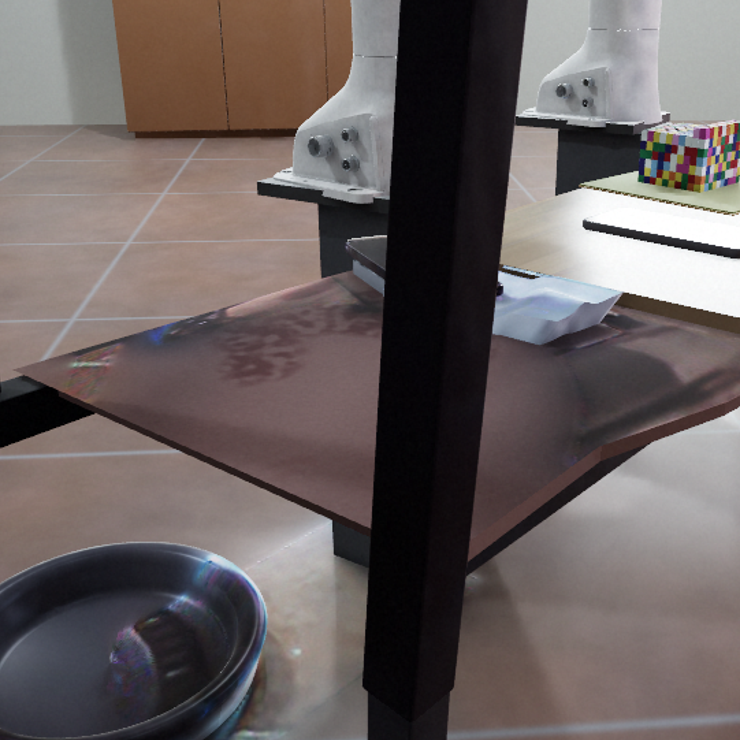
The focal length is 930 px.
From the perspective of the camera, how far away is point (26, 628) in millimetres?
1048

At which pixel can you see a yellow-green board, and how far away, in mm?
(721, 200), 939 mm

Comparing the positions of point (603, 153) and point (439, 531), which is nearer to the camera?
point (439, 531)

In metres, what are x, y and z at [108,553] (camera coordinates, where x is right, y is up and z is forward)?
(-0.306, -0.215, 1.111)

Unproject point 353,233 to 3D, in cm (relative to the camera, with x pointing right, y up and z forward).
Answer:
(-1.7, 14.6, 99.0)

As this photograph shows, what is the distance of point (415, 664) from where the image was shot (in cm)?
35.1

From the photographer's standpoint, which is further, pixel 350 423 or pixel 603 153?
pixel 603 153

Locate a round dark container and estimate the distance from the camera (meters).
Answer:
(103, 643), 1.028 meters

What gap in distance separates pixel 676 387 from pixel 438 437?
0.291 metres

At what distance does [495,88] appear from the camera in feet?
0.882

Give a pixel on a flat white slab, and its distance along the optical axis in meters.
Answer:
(706, 235), 0.790 meters

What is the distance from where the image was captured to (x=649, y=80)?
1.405 m

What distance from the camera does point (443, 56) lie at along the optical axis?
26.1 cm

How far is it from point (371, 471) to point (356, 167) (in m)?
0.558

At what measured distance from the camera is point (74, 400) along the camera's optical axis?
582mm

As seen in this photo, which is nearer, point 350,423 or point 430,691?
point 430,691

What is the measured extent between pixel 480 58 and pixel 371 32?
698mm

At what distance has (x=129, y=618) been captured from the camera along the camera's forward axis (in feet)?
3.493

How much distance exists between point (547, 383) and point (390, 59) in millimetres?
480

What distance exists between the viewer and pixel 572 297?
2.113ft

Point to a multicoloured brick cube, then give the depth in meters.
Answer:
(706, 164), 0.967 meters
